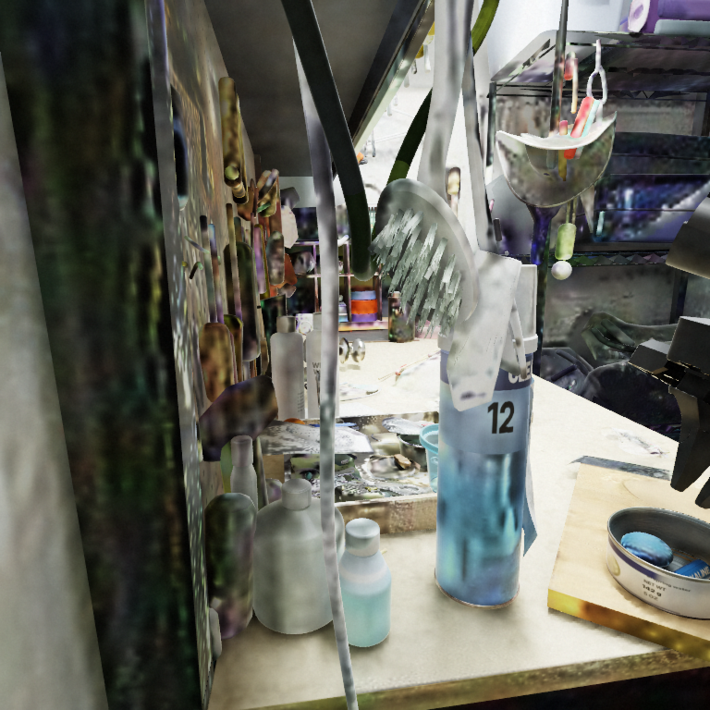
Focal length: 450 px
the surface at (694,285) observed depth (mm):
1873
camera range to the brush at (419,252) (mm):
196
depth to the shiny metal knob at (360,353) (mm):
1085
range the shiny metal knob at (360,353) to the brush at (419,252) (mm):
891
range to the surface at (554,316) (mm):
1929
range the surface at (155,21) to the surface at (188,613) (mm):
296
